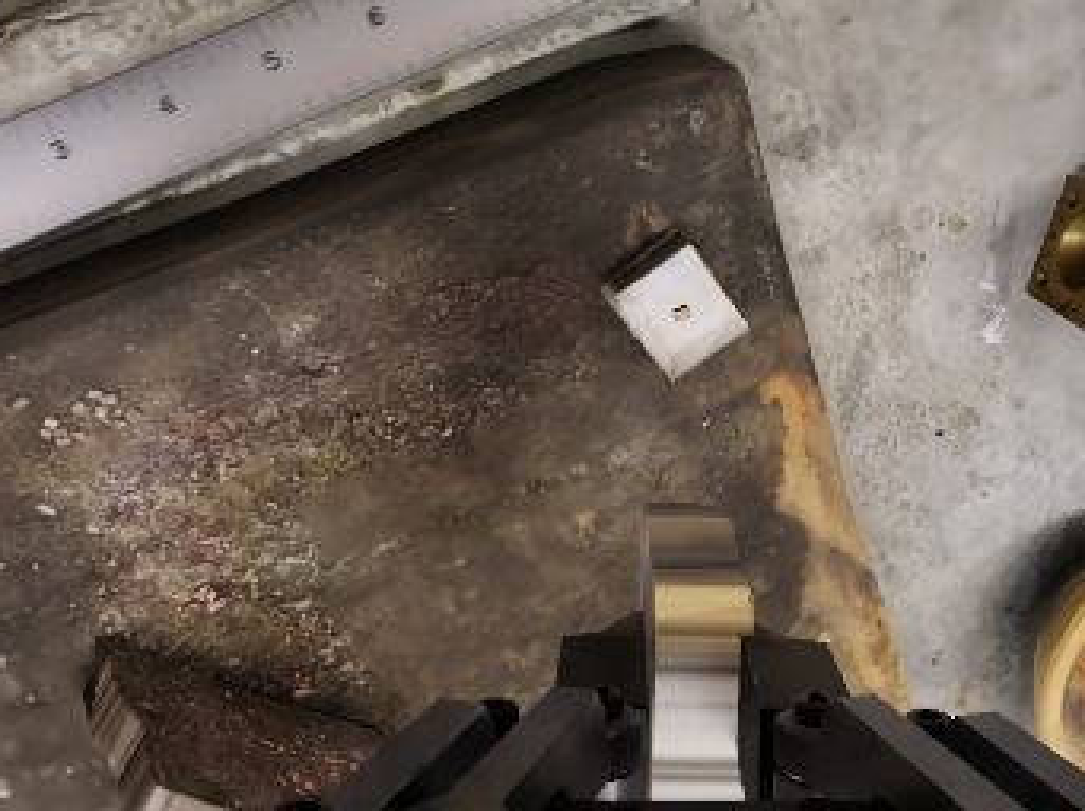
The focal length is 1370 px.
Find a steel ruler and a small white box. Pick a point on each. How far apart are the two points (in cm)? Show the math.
Steel ruler: at (415, 27), depth ≈ 31.5 cm
Small white box: at (650, 278), depth ≈ 31.6 cm
Difference in the image plane ≈ 7.9 cm
Depth difference = 31.6 − 31.5 = 0.1 cm
Total distance = √(difference in the image plane² + depth difference²) = √(7.9² + 0.1²) = 7.9 cm
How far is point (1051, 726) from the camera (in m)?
0.411
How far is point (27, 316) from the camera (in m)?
0.293
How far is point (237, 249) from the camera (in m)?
0.298
